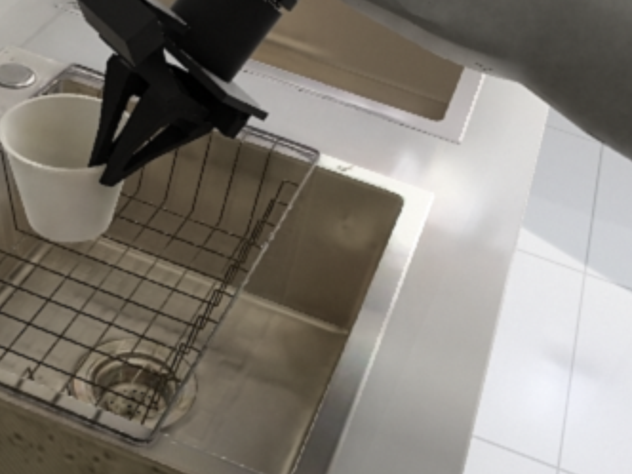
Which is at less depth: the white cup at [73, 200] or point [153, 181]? the white cup at [73, 200]
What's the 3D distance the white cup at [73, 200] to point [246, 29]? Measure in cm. approx. 16.1cm
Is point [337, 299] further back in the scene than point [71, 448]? yes
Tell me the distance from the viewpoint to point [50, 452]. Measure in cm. approx. 60.2cm
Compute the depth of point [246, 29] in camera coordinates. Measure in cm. approx. 57.3cm
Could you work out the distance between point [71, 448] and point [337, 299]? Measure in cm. approx. 39.6cm
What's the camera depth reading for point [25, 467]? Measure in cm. approx. 62.0cm
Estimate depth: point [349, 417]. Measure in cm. approx. 63.7cm
